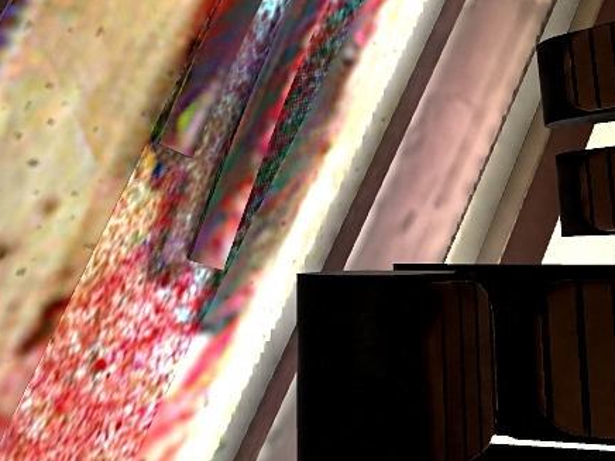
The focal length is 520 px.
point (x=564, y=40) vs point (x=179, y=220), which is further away It would be point (x=179, y=220).
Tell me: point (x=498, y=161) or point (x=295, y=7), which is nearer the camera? Point (x=295, y=7) is the nearer one.
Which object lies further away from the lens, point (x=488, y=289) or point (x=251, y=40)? Point (x=251, y=40) sits farther back.
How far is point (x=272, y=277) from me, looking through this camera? About 17.4 centimeters from the camera.
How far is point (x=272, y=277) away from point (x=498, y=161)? Straight line: 8.9 centimeters.
